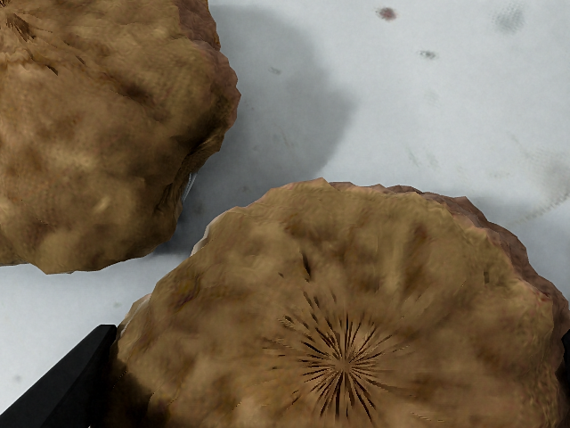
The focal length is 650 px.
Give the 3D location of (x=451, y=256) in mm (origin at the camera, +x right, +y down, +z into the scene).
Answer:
(26, 7, 100)

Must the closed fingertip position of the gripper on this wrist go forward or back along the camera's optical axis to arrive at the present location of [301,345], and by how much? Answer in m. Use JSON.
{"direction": "back", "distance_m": 0.021}

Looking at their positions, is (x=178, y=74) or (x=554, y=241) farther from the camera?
(x=554, y=241)

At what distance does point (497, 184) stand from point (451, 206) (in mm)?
67

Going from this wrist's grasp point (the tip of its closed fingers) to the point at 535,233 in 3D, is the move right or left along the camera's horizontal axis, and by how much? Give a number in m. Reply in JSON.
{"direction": "right", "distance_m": 0.057}

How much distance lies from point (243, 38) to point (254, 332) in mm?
119

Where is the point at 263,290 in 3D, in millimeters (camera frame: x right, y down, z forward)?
(-3, 12, 99)

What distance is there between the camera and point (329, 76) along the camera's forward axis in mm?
188

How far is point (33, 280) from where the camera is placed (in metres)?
0.163

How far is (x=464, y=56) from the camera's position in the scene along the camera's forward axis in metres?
0.191

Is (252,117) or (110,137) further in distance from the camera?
(252,117)

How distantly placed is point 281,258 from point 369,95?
0.094 m

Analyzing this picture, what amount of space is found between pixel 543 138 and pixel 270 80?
0.257 ft

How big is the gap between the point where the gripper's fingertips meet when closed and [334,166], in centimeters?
7.0

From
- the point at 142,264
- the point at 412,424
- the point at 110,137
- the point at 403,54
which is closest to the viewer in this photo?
the point at 412,424

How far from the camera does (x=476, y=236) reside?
0.106 m

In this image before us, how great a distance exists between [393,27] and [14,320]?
0.133 m

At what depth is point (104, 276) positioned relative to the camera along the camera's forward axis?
164 mm

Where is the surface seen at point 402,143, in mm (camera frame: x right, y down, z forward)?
(32, -20, 179)

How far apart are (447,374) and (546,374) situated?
18 mm

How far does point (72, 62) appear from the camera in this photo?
0.120 metres

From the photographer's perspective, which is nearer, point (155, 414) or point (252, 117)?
point (155, 414)

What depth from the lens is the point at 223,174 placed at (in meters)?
0.175

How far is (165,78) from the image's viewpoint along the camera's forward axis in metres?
0.125

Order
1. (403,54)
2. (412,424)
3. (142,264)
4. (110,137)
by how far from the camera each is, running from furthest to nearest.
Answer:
(403,54) → (142,264) → (110,137) → (412,424)

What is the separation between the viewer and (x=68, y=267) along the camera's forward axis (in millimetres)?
122

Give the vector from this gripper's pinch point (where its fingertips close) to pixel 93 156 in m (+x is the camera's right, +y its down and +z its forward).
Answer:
(-0.043, -0.035, 0.000)
